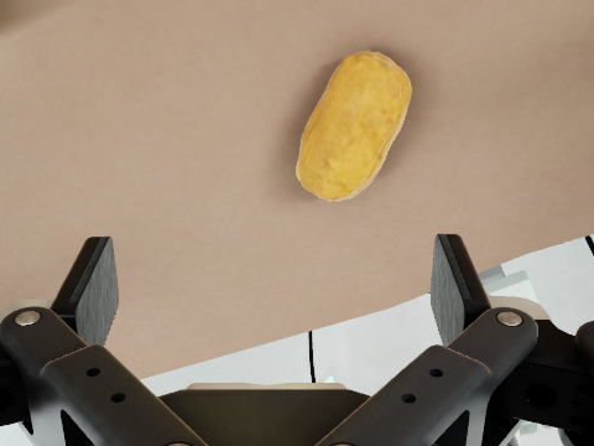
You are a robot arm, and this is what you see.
- I'd like the distance from the camera to the surface at column 446, row 312. (Unit: inches)
- Roughly 7.2 in from the viewpoint.
- I'd like the distance from the camera to the surface at column 181, row 109. (Unit: inches)
- Roughly 16.5 in from the viewpoint.
- I'd like the distance from the camera to the surface at column 293, row 55. (Unit: inches)
- Roughly 15.9 in from the viewpoint.
